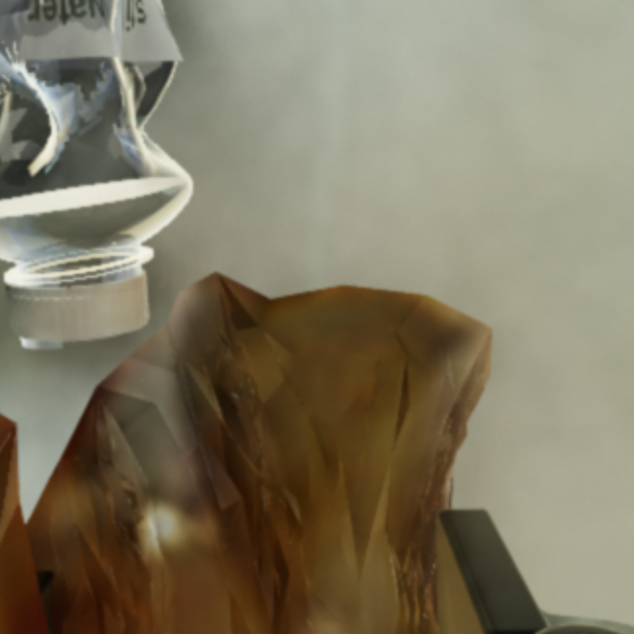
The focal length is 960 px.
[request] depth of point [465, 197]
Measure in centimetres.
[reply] 19.6 centimeters.
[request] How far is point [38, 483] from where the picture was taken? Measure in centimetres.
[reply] 23.1 centimeters.
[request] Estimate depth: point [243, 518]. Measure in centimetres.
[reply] 12.0 centimeters.
